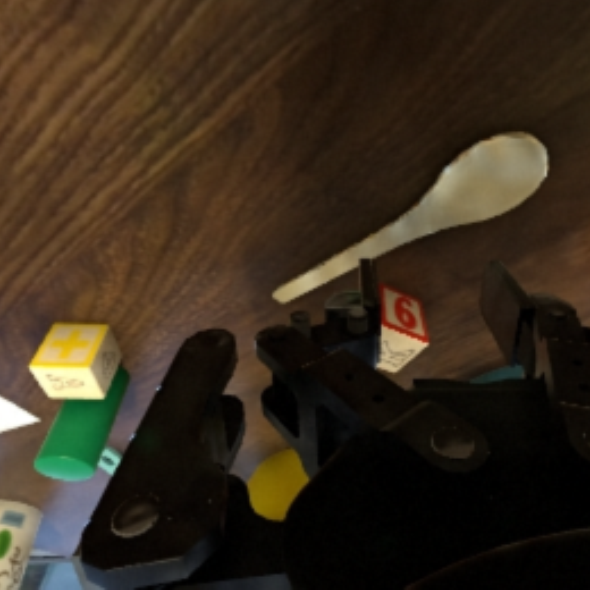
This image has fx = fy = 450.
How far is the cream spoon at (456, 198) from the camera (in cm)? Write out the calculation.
Actual span ≈ 12.6 cm
Endpoints: (307, 292), (543, 145)
Apparent span = √((543 - 307)² + (292 - 145)²) = 278 px
Depth = focal length · actual span / apparent span = 450 · 12.6 / 278 = 20.4 cm
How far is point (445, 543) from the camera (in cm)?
6.8
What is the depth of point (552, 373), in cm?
9.7
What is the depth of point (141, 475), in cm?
7.7
